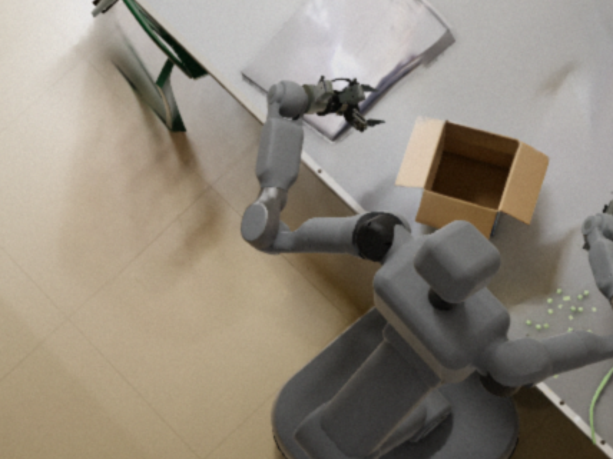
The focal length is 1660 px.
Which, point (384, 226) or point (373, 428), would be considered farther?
point (373, 428)

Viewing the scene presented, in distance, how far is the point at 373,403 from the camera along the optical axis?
420.8 centimetres

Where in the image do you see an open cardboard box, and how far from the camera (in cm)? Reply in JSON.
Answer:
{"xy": [497, 175], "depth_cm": 457.7}

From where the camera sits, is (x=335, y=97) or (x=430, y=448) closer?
(x=335, y=97)

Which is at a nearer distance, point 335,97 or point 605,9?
point 335,97

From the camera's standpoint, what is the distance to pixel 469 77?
4671 millimetres

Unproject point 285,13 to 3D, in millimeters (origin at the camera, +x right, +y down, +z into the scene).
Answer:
(-60, -618, 4757)

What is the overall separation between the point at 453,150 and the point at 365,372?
2.419 ft

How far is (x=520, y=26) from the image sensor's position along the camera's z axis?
185.31 inches

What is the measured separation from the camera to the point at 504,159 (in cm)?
452.1

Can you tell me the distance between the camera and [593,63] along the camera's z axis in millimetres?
4663

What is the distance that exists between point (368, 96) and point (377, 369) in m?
0.85

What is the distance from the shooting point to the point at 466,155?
4584mm

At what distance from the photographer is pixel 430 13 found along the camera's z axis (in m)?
4.69

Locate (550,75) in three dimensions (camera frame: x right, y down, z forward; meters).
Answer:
(0.677, -0.429, 4.660)

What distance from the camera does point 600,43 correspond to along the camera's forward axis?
4.68m

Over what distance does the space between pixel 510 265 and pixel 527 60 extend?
596 mm

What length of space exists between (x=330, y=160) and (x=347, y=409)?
0.75 metres
